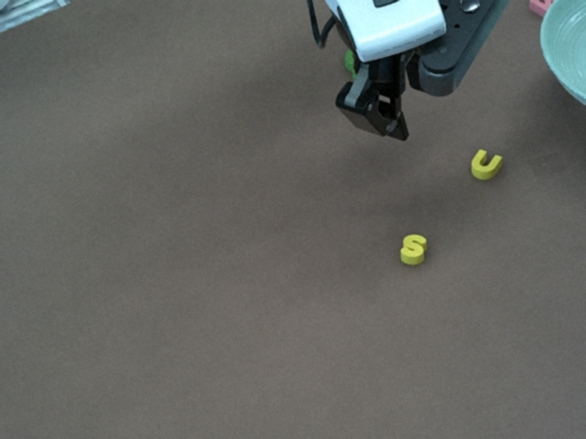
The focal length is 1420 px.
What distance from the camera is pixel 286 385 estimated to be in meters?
1.14

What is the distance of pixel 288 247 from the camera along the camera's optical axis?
4.058 feet

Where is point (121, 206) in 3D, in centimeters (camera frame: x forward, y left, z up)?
(128.7, 15.6, 1.2)

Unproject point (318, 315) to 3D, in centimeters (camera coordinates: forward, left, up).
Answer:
(118.4, -2.1, -8.1)

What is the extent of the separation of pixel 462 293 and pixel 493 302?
27 mm

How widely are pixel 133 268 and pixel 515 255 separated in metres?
0.33

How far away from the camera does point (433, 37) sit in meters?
0.98

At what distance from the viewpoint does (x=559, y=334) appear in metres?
1.15

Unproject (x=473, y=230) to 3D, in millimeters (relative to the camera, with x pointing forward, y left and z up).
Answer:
(1232, -157, -9)

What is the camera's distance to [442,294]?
1188mm

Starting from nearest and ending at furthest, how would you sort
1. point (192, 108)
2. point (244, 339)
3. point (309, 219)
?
point (244, 339) < point (309, 219) < point (192, 108)

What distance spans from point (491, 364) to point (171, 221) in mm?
319

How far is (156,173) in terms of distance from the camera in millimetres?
1311

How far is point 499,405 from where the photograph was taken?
1.11 meters

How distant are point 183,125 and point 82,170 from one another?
10.5cm

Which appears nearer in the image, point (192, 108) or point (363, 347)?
point (363, 347)

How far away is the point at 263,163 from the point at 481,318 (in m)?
0.27

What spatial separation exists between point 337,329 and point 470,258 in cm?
13.4

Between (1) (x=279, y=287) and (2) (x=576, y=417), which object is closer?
(2) (x=576, y=417)

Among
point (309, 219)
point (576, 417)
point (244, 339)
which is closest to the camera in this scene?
point (576, 417)

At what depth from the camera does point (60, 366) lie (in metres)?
1.17

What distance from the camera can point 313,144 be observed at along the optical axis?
1.32 metres

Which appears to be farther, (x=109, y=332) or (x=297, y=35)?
(x=297, y=35)
